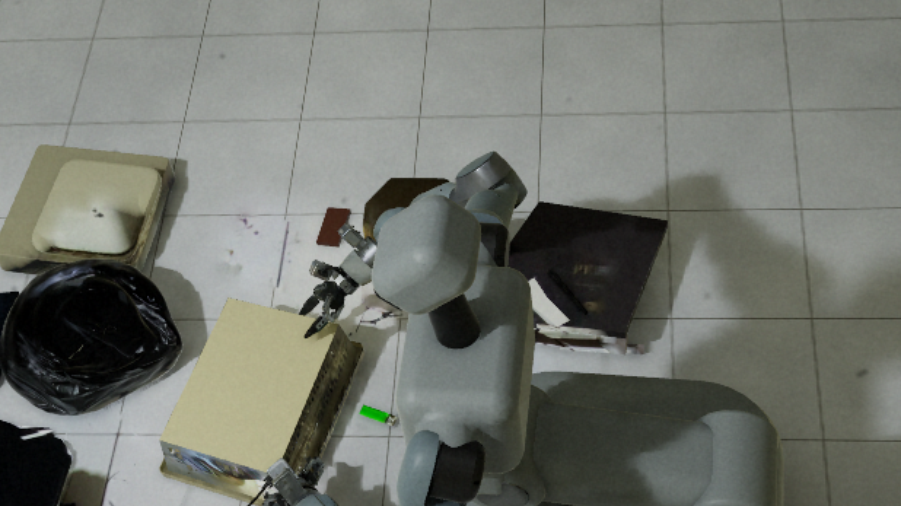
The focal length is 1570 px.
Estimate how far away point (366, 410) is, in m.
3.398
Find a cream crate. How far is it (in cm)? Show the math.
Position in the image: (225, 419)
Opposite edges: (221, 494), (296, 313)
Size in the image = √((296 − 221)² + (494 − 313)²) = 196 px
Real size ≈ 41.1 cm
Distance = focal length × real size ÷ size in the image = 1570 × 41.1 ÷ 196 = 329.2 cm
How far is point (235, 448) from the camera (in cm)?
322.8
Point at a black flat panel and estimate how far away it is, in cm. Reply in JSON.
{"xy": [13, 467], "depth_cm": 339.5}
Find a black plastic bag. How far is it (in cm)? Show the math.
Position in the image: (32, 355)
Opposite edges: (4, 376), (161, 294)
Size in the image = √((161 − 4)² + (376 − 294)²) = 177 px
Real size ≈ 39.3 cm
Distance = focal length × real size ÷ size in the image = 1570 × 39.3 ÷ 177 = 348.6 cm
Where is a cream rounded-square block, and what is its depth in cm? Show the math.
Position in the image: (96, 220)
Opposite edges: (45, 204), (150, 216)
Size in the image = √((150 − 45)² + (216 − 204)²) = 106 px
Real size ≈ 25.8 cm
Distance = focal length × real size ÷ size in the image = 1570 × 25.8 ÷ 106 = 382.1 cm
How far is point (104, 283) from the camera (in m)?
3.581
